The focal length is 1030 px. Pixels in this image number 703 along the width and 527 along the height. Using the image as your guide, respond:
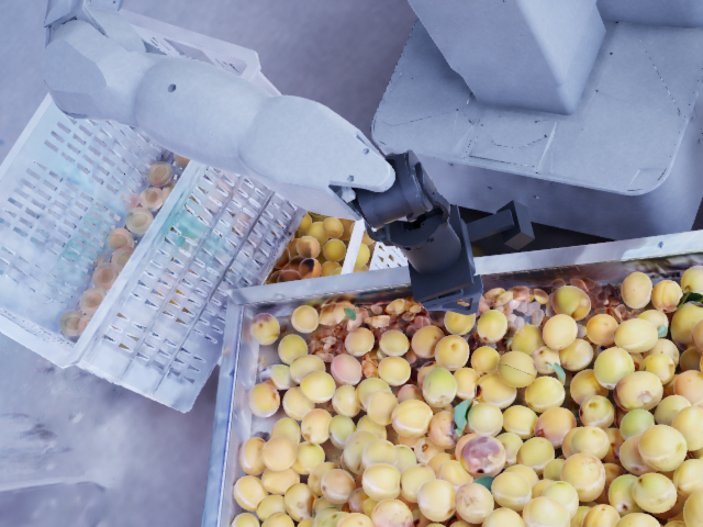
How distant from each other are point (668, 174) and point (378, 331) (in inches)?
18.32

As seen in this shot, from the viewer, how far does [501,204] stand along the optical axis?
168.4cm

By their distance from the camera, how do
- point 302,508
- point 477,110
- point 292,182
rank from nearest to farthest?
point 292,182
point 302,508
point 477,110

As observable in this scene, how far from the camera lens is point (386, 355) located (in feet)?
4.345

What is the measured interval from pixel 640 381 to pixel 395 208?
1.101ft

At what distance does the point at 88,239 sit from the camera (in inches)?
68.59

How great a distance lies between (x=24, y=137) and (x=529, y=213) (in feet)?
2.642

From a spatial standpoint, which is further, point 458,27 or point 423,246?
point 458,27

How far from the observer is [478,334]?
126.6 cm

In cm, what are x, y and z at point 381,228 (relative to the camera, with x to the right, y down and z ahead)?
(3.1, -3.5, 104.7)

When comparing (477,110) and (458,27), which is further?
(477,110)

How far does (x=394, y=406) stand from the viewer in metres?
1.239

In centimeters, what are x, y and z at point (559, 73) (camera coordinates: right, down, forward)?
(29.0, -26.6, 143.5)

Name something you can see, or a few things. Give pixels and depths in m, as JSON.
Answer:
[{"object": "apricot", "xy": [491, 332], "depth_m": 1.231}, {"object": "white crate", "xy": [244, 240], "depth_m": 1.542}]

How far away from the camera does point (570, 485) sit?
40.80 inches

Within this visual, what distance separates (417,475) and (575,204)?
59.7cm

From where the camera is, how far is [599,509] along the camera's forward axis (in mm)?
1011

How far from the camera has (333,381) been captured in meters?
1.307
